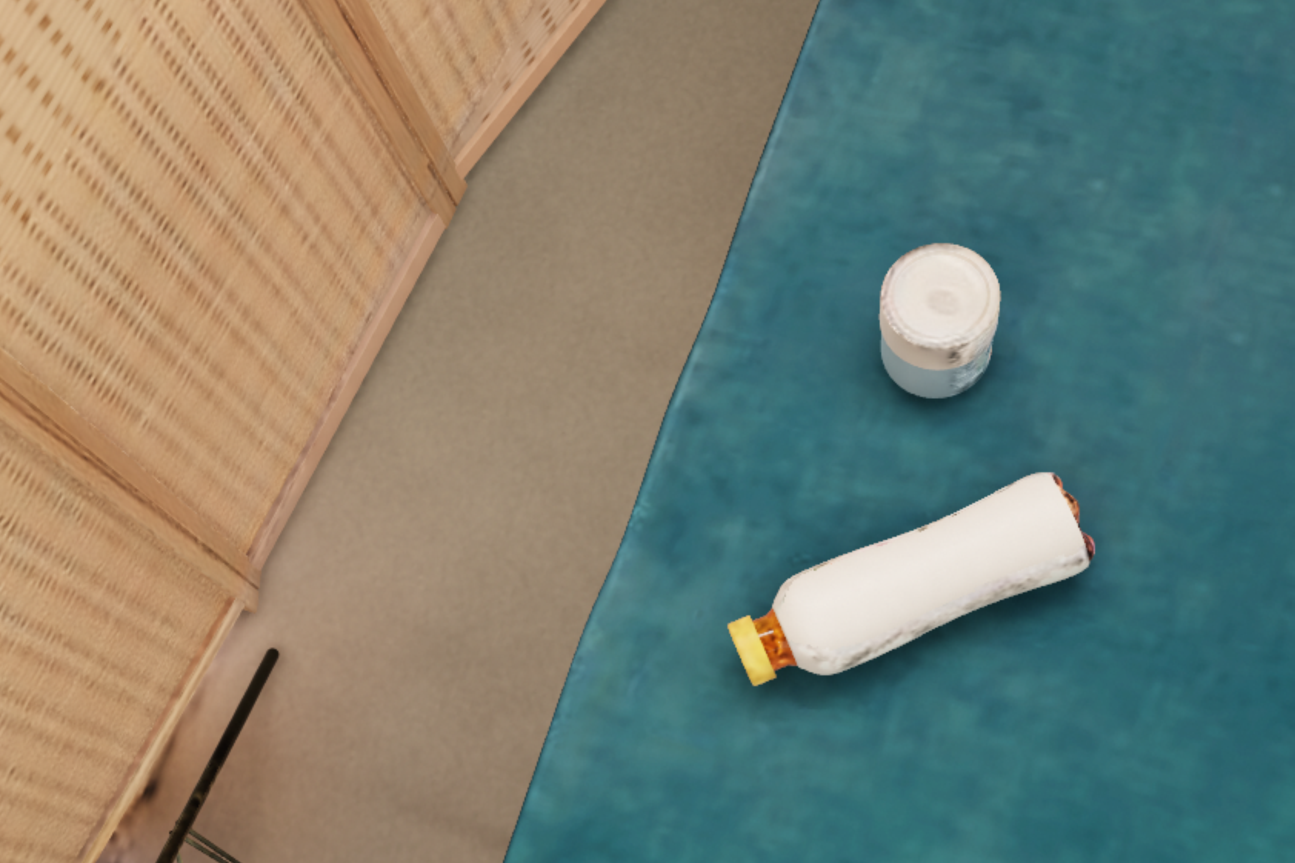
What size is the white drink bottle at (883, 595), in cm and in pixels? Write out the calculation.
True size ≈ 20.2 cm
Opposite edges: (763, 647), (1079, 513)
Size in pixels = √((1079 - 763)² + (647 - 513)²) = 343 px
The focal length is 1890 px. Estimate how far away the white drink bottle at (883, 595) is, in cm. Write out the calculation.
Distance from the camera = focal length × true size / size in pixels = 1890 × 20.2 / 343 = 111.3 cm
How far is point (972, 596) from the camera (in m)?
1.12
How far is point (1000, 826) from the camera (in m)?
1.11
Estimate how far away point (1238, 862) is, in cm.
107.2
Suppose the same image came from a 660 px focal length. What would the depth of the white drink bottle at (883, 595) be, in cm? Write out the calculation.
Distance from the camera = focal length × true size / size in pixels = 660 × 20.2 / 343 = 38.9 cm
